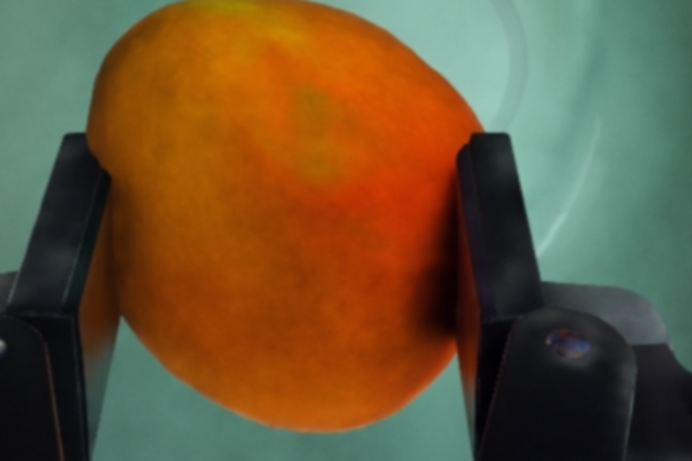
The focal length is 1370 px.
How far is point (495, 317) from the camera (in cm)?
13.6
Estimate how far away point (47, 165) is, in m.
0.250
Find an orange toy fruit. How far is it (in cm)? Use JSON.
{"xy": [264, 311], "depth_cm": 15.4}
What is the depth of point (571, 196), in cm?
27.4
